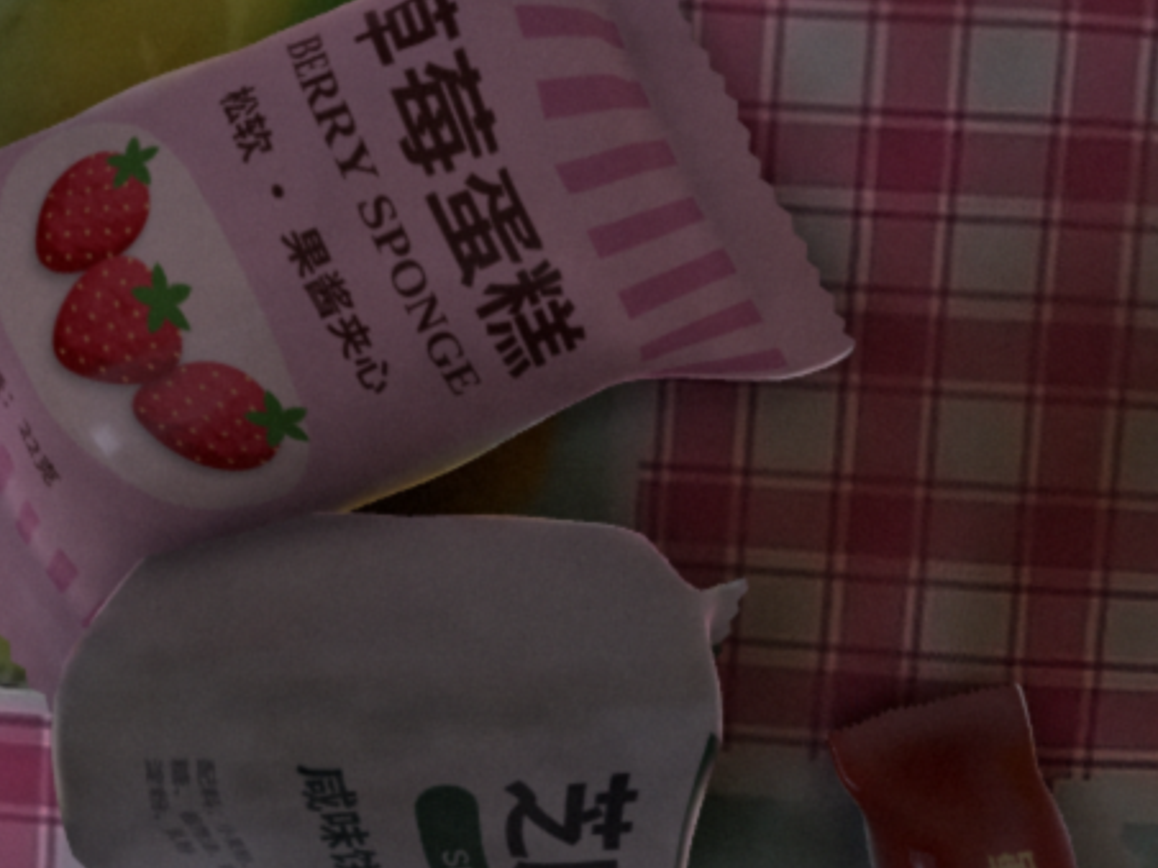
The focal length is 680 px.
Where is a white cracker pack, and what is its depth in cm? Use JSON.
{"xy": [490, 692], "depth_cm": 5.1}
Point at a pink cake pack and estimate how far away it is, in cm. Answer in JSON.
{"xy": [521, 129], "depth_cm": 6.4}
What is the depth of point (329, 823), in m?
0.055
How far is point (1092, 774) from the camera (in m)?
0.102
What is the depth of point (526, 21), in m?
0.065
